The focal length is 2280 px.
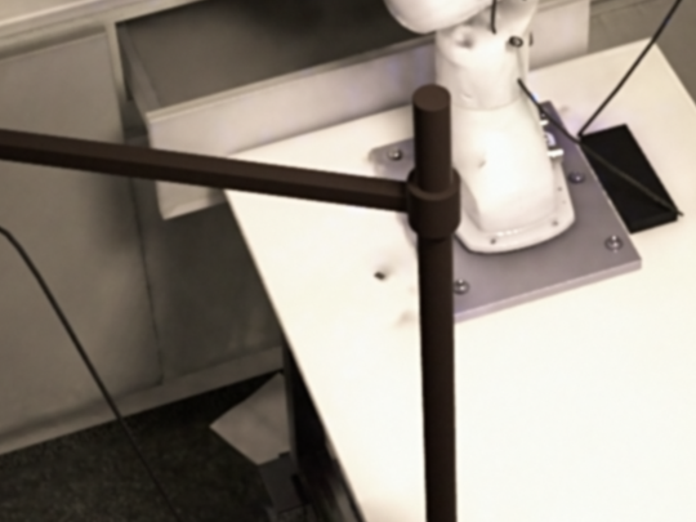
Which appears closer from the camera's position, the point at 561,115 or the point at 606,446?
the point at 606,446

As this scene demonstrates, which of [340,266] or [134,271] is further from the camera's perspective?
[134,271]

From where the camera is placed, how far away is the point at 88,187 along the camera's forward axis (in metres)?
3.126

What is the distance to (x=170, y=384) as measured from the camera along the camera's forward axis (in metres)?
3.568

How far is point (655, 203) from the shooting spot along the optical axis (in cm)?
278.3

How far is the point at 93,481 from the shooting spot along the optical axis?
11.479 feet

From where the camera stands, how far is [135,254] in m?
3.250

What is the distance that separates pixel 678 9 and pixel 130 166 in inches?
56.59

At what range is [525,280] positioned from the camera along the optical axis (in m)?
2.715

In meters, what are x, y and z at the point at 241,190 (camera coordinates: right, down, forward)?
(-0.095, -0.063, 2.041)

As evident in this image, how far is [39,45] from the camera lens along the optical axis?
2.933 metres

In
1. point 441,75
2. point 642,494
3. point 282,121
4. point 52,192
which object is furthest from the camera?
point 52,192

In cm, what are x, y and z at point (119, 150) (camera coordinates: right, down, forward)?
(-20.5, -10.0, 205.5)

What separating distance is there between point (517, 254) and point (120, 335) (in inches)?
32.52

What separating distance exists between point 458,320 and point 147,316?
782 millimetres

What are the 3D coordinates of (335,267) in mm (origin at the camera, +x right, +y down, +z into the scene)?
(-15, 8, 2773)

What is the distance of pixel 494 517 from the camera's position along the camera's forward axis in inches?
98.82

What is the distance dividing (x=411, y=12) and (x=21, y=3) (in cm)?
60.9

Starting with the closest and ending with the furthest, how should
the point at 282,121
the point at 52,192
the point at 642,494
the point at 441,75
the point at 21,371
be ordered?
the point at 642,494 → the point at 441,75 → the point at 282,121 → the point at 52,192 → the point at 21,371

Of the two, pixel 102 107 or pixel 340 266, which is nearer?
pixel 340 266

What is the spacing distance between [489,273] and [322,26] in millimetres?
566

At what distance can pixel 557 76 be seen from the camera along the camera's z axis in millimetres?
2975

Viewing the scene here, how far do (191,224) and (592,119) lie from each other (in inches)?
26.95
